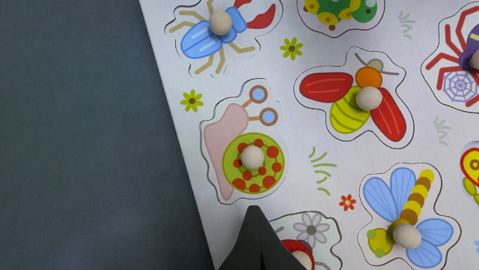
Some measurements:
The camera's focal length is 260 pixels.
(1) How far is pixel (2, 49) from where the picture was taken?
(A) 3.2 in
(B) 6.4 in
Solution: (B)
(2) How far is pixel (2, 49) displaced sideways from the gripper fingers?
(A) right 6.0 in
(B) left 6.0 in
Solution: (B)
(3) Is pixel (78, 161) within a radius of 8 in around the gripper fingertips?
(A) Yes
(B) No
Solution: (A)
(4) How much more must the gripper move forward for its fingers to be level with pixel (321, 185)?
(A) 0.6 in
(B) 1.2 in
Solution: (B)
(5) Does aligning the hand with pixel (321, 185) involve moving right?
(A) No
(B) Yes
Solution: (B)
